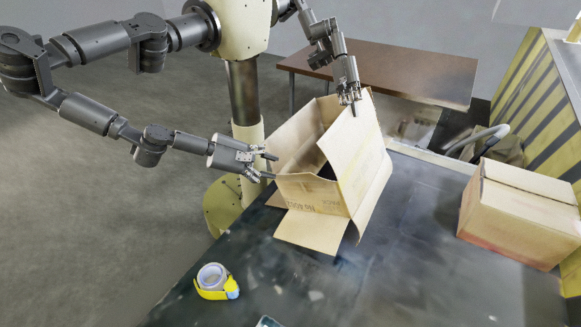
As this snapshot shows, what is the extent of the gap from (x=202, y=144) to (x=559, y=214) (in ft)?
3.83

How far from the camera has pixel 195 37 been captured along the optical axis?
0.88 metres

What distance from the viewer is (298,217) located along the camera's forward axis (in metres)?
1.05

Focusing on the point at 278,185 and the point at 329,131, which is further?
the point at 278,185

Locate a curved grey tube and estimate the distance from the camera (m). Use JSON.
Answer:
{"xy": [501, 131], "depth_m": 1.424}

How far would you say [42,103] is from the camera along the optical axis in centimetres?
58.9

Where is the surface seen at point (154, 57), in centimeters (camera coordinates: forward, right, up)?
(79.9, -39.9, 31.1)

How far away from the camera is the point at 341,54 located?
1014 mm

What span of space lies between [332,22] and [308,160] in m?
0.56

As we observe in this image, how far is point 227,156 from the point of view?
2.439 ft

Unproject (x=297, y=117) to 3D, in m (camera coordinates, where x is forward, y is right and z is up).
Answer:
(1.180, 0.031, 0.199)

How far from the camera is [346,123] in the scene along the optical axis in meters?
0.97

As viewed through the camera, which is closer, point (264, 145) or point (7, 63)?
point (7, 63)

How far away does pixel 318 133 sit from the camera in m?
1.32

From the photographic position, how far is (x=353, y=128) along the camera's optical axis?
1.00 meters

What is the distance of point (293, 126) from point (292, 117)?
36 mm

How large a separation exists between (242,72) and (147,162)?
2.003 feet

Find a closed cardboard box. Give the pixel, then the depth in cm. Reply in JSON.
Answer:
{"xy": [550, 218], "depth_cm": 90.4}

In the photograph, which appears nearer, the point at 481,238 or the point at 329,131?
the point at 329,131
